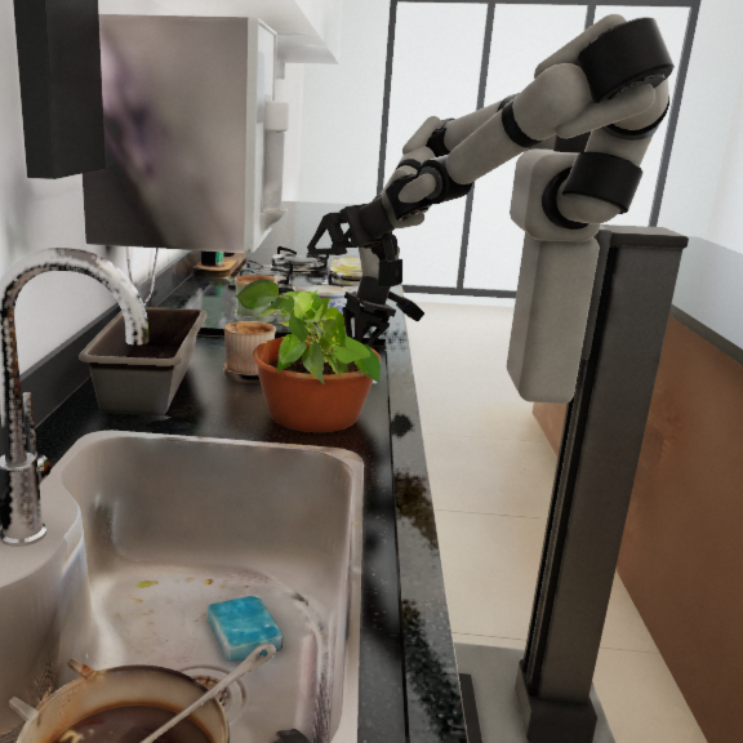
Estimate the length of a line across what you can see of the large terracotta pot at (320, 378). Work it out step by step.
True size: about 23.6 cm
Edges: (297, 291), (337, 430)
Size in pixels = sqrt((337 - 297)^2 + (430 - 291)^2) = 145 px
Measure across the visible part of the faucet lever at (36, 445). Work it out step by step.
True size: about 10.3 cm
Edges: (23, 397), (45, 478)
Size in pixels = sqrt((45 - 23)^2 + (478 - 397)^2) = 84 px
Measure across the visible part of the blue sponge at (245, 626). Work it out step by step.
True size: about 8.6 cm
Edges: (214, 634), (274, 620)
Size in pixels = sqrt((274 - 214)^2 + (634 - 620)^2) = 62 px
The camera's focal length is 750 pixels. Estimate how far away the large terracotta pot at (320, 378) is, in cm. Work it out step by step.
Depth = focal length * true size / size in pixels = 750 * 23.6 / 145 = 122.1 cm
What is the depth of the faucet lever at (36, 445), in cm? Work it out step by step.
Depth = focal length * true size / size in pixels = 750 * 10.3 / 84 = 92.0 cm
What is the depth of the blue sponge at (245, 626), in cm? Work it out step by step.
Depth = focal length * true size / size in pixels = 750 * 8.6 / 62 = 104.0 cm
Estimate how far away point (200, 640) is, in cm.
105.5
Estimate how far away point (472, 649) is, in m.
1.782
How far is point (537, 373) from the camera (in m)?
1.261
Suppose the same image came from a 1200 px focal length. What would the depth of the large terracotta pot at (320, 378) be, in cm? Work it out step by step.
Depth = focal length * true size / size in pixels = 1200 * 23.6 / 145 = 195.3 cm
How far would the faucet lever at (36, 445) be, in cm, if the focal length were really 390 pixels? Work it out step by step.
Depth = focal length * true size / size in pixels = 390 * 10.3 / 84 = 47.8 cm
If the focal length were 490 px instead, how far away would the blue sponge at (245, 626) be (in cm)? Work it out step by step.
Depth = focal length * true size / size in pixels = 490 * 8.6 / 62 = 68.0 cm
